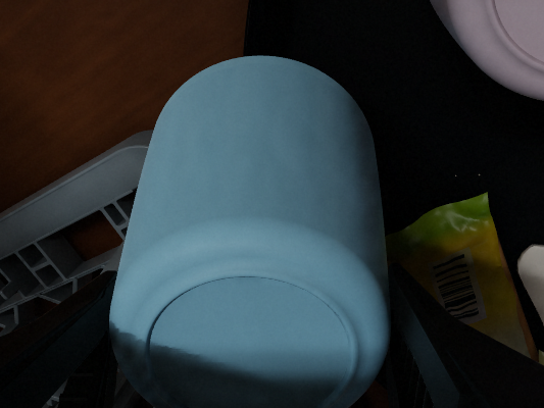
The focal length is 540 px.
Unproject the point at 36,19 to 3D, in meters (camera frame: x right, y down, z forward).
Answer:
(-0.106, -0.083, 0.245)

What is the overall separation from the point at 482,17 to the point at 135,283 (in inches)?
3.44

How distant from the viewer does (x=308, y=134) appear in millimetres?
126

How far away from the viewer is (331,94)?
0.154m

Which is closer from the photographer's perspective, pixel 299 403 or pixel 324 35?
pixel 299 403

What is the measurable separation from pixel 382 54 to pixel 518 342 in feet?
0.443

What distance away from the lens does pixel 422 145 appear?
0.715 ft

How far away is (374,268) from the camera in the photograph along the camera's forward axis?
0.104 m

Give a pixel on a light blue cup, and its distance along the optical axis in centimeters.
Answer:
(237, 268), 9.5 centimeters

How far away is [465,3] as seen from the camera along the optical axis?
0.110 m

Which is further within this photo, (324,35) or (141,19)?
(141,19)

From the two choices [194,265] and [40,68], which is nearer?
[194,265]

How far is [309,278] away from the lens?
0.096 metres

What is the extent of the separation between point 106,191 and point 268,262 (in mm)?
181

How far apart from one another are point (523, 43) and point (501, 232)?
13.4 cm

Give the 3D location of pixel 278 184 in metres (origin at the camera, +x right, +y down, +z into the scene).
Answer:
(0.001, -0.004, 0.106)

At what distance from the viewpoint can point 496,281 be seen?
8.67 inches

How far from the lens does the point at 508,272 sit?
0.225 metres
